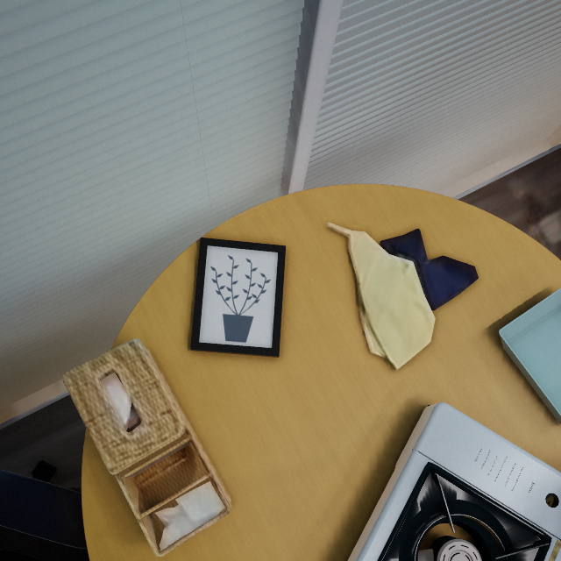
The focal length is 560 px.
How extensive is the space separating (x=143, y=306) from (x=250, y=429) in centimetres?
28.8

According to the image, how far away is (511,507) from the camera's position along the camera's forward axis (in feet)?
2.83

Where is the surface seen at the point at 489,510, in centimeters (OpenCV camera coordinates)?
(32.1, 35.3, 86.1)

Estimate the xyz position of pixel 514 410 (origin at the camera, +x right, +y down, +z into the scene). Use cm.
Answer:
(41.2, 22.9, 98.6)

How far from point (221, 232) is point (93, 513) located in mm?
524

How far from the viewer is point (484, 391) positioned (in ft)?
3.26

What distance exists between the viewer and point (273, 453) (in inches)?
37.15

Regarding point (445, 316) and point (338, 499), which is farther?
point (445, 316)

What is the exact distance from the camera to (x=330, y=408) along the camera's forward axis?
3.185ft

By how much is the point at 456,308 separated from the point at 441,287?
0.163 feet

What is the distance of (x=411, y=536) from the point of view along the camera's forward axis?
2.789ft

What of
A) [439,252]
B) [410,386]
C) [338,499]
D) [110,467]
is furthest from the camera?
[439,252]

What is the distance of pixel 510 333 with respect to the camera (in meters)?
1.01

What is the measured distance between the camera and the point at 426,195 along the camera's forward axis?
110.2 centimetres

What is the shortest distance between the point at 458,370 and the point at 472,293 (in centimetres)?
14.9

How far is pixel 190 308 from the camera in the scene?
100.9cm

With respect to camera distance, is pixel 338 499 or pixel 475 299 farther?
pixel 475 299
